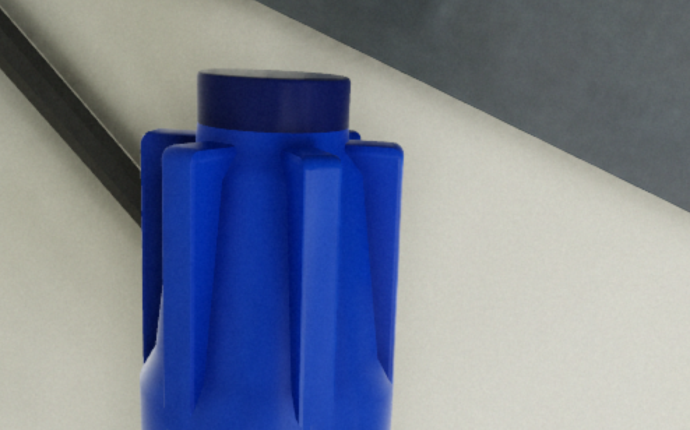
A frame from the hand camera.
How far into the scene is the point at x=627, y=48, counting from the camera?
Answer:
Somewhere near 8.9 cm.
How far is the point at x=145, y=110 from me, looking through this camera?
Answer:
The point at x=145, y=110 sits about 9.4 cm away.
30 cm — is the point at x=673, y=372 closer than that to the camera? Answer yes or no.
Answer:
yes
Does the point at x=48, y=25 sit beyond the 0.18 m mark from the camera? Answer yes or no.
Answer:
no
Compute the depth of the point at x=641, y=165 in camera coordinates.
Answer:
Close to 9.3 cm.
